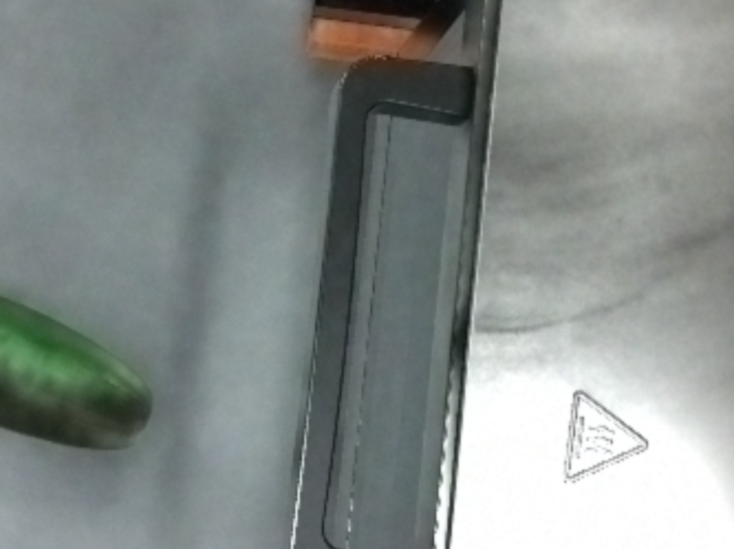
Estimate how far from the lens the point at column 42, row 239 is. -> 822 millimeters
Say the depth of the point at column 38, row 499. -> 800 millimeters
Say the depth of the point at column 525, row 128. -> 634 millimeters
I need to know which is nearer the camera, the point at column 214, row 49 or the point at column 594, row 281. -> the point at column 594, row 281
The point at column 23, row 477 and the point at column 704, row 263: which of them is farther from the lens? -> the point at column 23, row 477
